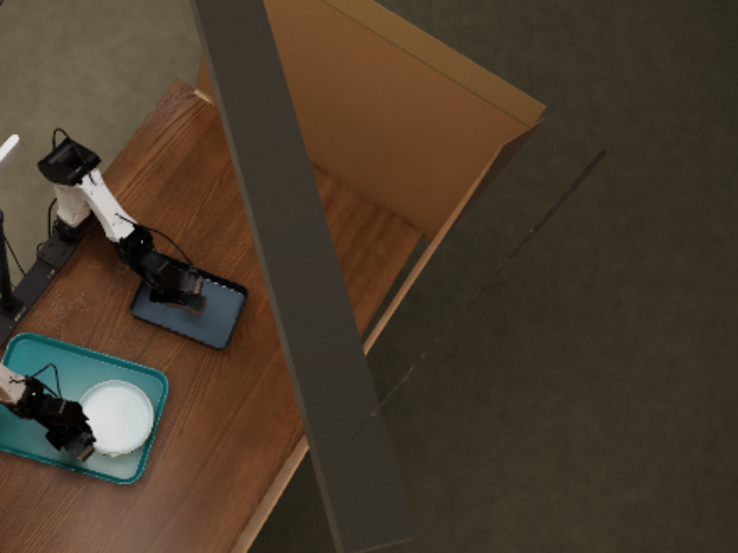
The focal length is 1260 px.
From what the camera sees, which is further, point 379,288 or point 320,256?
point 379,288

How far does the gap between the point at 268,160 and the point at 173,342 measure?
1826 millimetres

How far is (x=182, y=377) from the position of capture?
124.00 inches

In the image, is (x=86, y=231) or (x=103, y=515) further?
(x=86, y=231)

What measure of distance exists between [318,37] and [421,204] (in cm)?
59.6

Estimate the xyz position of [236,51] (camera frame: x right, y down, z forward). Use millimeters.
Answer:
(-155, -262, 1458)

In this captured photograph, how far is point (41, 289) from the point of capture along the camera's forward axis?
3.130 m

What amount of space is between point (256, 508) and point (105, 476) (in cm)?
37.4

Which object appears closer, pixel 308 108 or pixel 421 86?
pixel 421 86

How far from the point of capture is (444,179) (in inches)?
125.49

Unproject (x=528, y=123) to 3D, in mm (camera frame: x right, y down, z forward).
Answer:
(358, -344, 2826)

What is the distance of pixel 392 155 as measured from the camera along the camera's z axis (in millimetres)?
3220

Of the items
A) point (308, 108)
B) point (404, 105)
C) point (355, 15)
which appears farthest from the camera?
point (308, 108)

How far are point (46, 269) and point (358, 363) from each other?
197.3cm

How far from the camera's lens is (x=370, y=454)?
4.329 ft

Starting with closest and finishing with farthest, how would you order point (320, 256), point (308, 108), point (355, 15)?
point (320, 256), point (355, 15), point (308, 108)

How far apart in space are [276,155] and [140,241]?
1555mm

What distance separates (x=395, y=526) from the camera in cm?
129.8

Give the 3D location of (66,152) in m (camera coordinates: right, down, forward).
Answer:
(-0.685, -0.282, 2.830)

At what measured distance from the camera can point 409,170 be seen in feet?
10.625

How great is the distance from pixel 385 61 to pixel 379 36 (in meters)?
0.081

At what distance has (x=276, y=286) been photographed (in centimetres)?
136.4

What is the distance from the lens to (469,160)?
3063 mm
